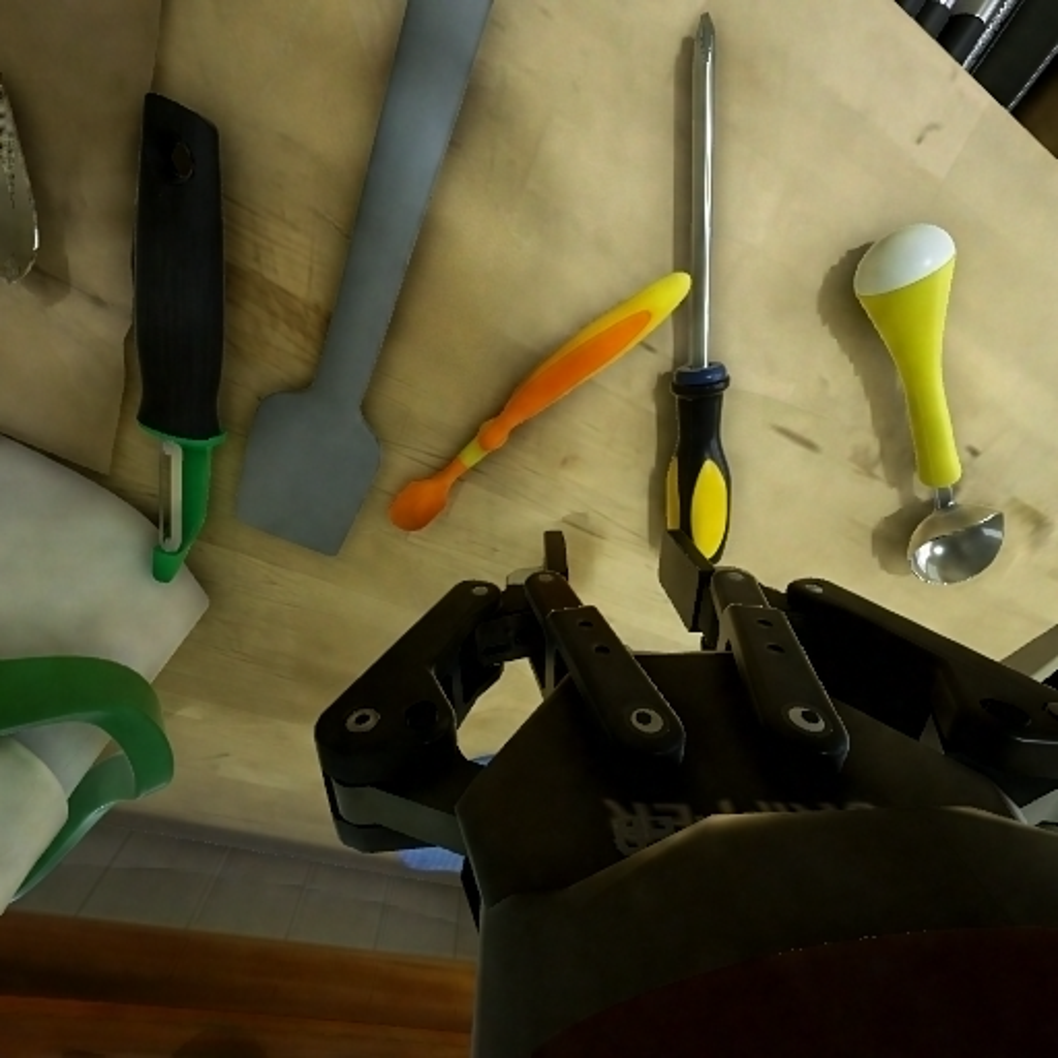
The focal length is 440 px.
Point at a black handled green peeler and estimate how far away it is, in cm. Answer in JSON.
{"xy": [189, 406], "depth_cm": 17.5}
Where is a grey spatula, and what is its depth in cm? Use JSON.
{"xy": [300, 443], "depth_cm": 19.7}
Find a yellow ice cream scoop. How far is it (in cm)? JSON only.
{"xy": [908, 279], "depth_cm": 15.0}
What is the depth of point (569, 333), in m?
0.182
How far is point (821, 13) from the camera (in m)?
0.135
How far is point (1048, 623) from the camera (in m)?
0.277
